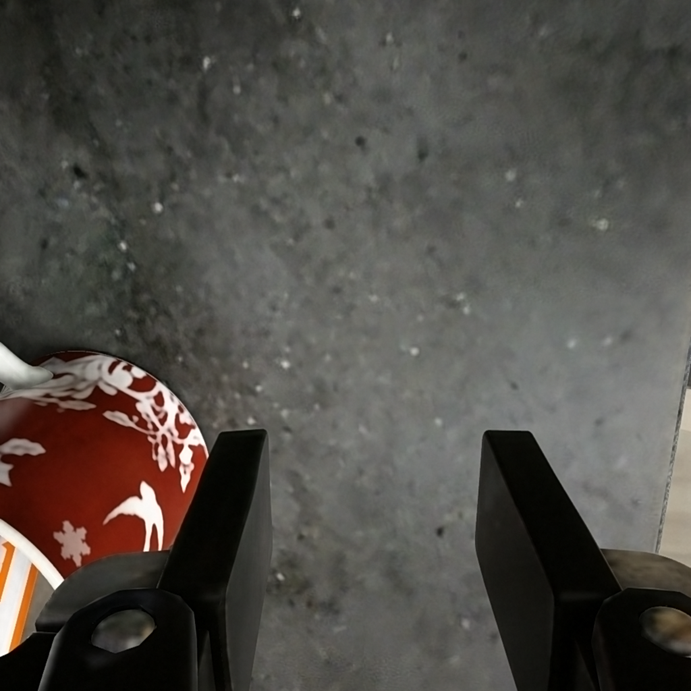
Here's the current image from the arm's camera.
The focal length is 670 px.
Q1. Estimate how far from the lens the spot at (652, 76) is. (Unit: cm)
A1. About 18.9 centimeters.

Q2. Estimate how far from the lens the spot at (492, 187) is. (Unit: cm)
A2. About 20.7 centimeters.

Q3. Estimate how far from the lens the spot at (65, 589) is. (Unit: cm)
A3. About 6.9 centimeters.

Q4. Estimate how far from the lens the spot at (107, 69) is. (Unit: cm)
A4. About 21.3 centimeters.

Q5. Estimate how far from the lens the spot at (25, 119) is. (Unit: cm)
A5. About 22.4 centimeters.

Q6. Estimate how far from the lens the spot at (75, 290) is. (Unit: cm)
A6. About 24.4 centimeters.

